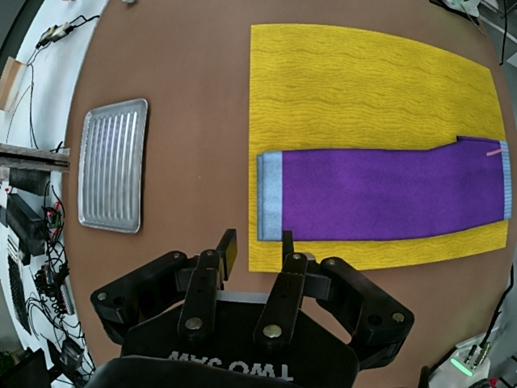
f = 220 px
> In which direction and by how much should the end effector translate sideways to align with the board seen at (428,90) in centimetres? Answer in JSON. Count right as positive.
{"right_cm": 25}
> In which direction and by how much should the end effector translate sideways to align with the purple trousers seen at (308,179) in centimetres? Answer in JSON. Count right as positive.
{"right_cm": 5}
> In which direction and by how much should the end effector translate sideways to align with the grey ridged tray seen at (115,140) in centimetres? Answer in JSON. Count right as positive.
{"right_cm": -31}
> In which direction and by how much should the end effector translate sideways to align with the point at (338,224) in centimetres? Answer in JSON. Positive means right.
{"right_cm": 9}
